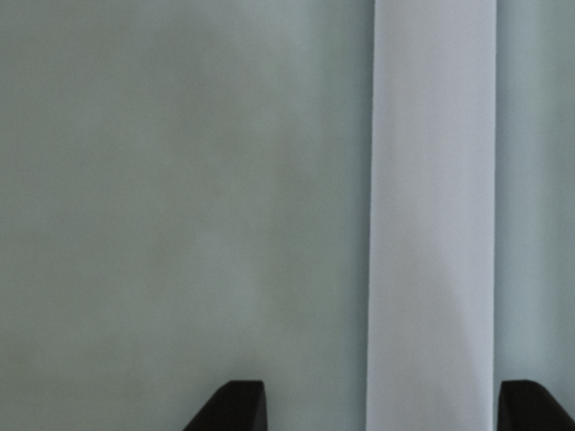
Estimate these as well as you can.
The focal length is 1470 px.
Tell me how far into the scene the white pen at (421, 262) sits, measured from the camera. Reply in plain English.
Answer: Close to 119 mm.
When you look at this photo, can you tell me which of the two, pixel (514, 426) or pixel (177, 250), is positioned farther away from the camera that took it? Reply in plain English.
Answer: Pixel (177, 250).
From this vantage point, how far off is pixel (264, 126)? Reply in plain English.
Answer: Its depth is about 132 mm.
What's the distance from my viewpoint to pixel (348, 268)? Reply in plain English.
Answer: The depth is 130 mm.
